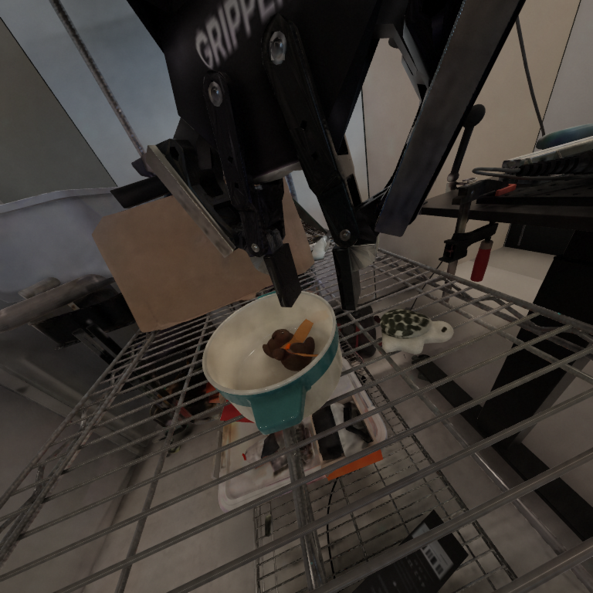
**Question:** Assess if the spot at pixel column 580, row 429 is at a larger distance from the camera than the spot at pixel column 296, row 360. Return JSON.
**Answer:** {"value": true}

**Question:** Would the brown toy at column 290, row 355 be more than 10cm from the camera in this shot? Return JSON.
**Answer:** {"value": true}

**Question:** Please report the distance between the lens and the spot at pixel column 447, row 200. Measure in cm. Return JSON.
**Answer:** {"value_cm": 41.8}

**Question:** Which is closer: the spot at pixel column 545, row 289, the spot at pixel column 504, row 556? Return JSON.
**Answer:** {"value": "spot at pixel column 545, row 289"}

